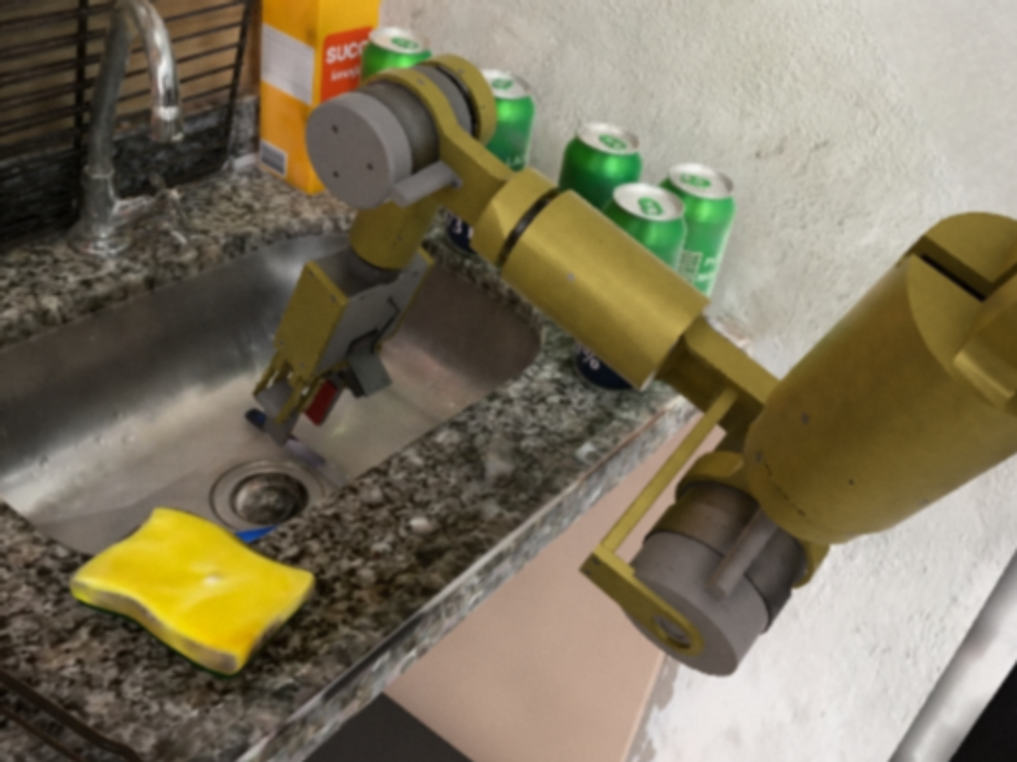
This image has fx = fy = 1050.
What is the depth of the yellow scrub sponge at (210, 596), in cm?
60.6
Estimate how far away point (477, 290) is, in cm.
95.8
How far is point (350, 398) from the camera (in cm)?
98.7
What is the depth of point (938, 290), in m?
0.36
